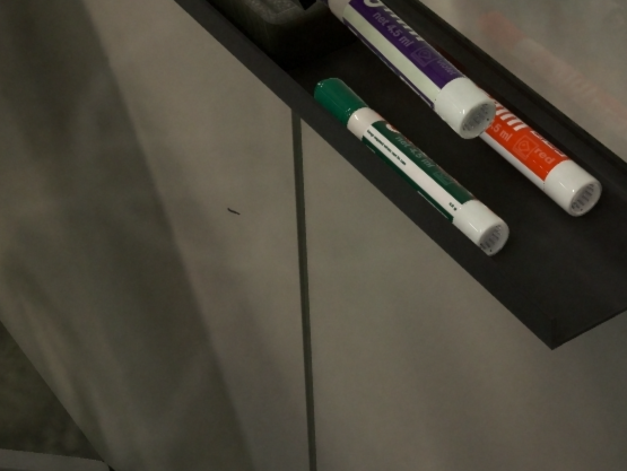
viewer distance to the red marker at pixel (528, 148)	0.7 m
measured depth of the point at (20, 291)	1.7 m
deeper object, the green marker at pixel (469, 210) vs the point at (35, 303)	the point at (35, 303)
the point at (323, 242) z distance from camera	0.9 m
